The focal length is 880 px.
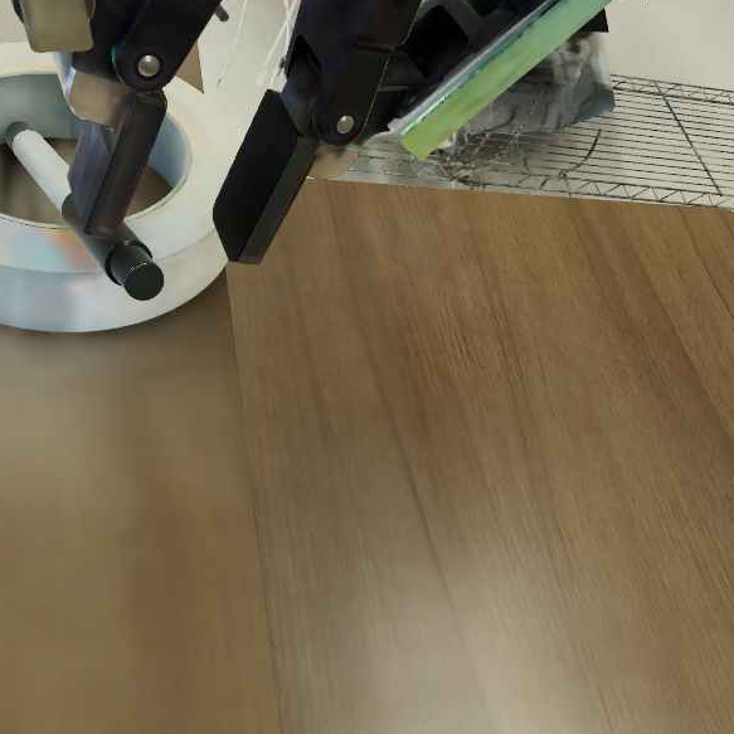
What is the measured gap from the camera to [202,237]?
262mm

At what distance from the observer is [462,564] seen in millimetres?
389

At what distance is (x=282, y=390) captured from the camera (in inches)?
17.07

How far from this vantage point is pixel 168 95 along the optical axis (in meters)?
0.305

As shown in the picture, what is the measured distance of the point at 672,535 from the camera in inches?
16.90

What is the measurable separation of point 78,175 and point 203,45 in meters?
1.941

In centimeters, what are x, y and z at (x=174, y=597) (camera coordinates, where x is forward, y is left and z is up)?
(21.0, 4.7, -5.7)

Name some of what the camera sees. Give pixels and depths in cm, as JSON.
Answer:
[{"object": "marker", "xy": [24, 137], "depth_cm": 28.8}]

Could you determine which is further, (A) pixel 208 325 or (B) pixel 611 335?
(B) pixel 611 335

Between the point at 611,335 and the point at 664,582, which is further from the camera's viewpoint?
the point at 611,335

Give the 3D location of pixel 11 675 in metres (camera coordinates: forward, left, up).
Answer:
(0.189, 0.079, -0.069)

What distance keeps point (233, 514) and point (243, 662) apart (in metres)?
0.042

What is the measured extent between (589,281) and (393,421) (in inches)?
7.21

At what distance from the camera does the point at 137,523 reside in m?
0.222

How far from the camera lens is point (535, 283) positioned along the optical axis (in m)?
0.535

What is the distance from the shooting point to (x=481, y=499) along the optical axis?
41.7 cm

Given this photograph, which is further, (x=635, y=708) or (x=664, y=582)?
(x=664, y=582)

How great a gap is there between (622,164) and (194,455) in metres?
1.994
